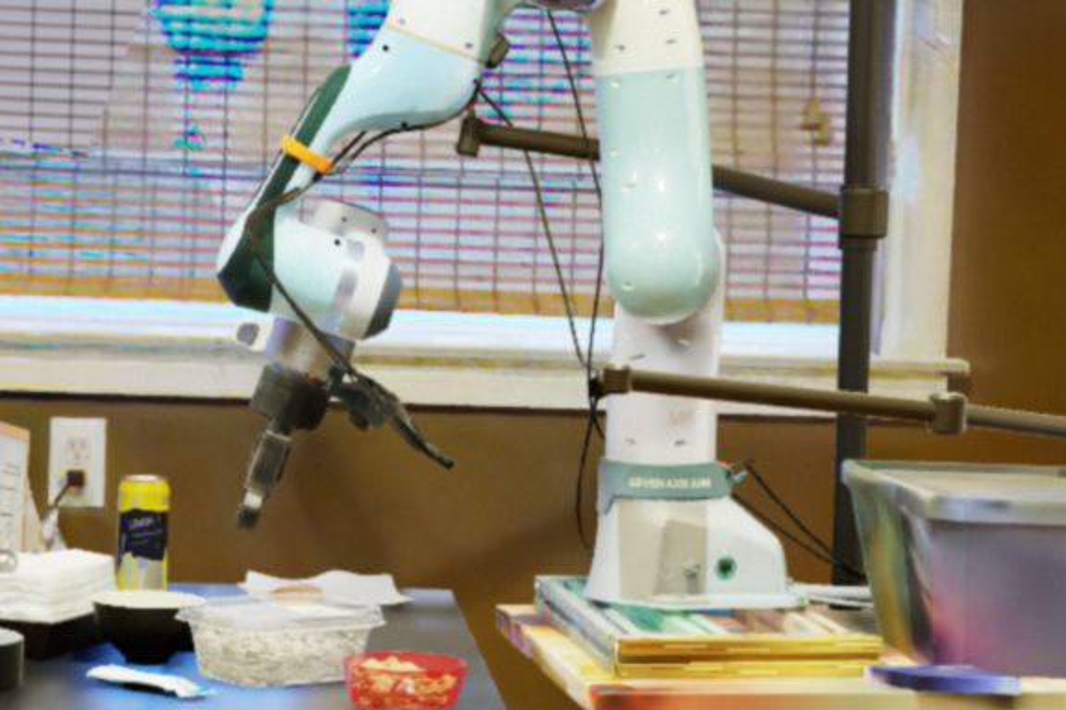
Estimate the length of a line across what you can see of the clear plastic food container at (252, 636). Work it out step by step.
Real size ≈ 17.1 cm
Edge pixels: (194, 645), (367, 633)
Size in the image = sqrt((367 - 194)^2 + (645 - 633)^2) = 173 px
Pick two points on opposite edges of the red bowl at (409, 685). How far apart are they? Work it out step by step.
Real size ≈ 11.0 cm
Edge pixels: (346, 684), (462, 684)
Size in the image = 462 - 346 = 116 px
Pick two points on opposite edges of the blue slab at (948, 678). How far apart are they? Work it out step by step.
Real size ≈ 15.4 cm
Edge pixels: (864, 675), (1021, 681)
Size in the image = sqrt((1021 - 864)^2 + (681 - 675)^2) = 157 px
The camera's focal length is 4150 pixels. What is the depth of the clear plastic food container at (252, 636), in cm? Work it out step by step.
Depth = focal length * real size / size in the image = 4150 * 17.1 / 173 = 410.2 cm
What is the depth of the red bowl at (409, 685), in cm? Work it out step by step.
Depth = focal length * real size / size in the image = 4150 * 11.0 / 116 = 393.5 cm
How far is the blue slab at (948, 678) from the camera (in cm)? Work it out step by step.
Depth = focal length * real size / size in the image = 4150 * 15.4 / 157 = 407.1 cm
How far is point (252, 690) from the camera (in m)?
4.04
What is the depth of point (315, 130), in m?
4.09
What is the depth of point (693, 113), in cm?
407.7
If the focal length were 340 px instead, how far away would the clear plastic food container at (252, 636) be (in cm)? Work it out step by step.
Depth = focal length * real size / size in the image = 340 * 17.1 / 173 = 33.6 cm
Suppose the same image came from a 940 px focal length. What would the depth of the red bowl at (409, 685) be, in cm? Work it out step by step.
Depth = focal length * real size / size in the image = 940 * 11.0 / 116 = 89.1 cm
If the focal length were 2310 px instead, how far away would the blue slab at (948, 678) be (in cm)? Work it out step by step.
Depth = focal length * real size / size in the image = 2310 * 15.4 / 157 = 226.6 cm
